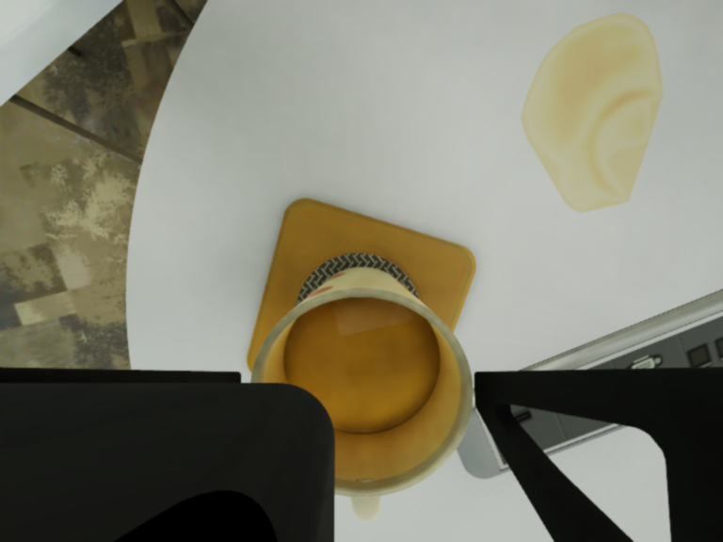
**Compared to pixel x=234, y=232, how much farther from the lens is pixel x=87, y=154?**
691 mm

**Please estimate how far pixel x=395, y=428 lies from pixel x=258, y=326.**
125 mm

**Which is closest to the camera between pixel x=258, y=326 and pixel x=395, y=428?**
pixel x=395, y=428

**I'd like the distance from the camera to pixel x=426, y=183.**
172 mm

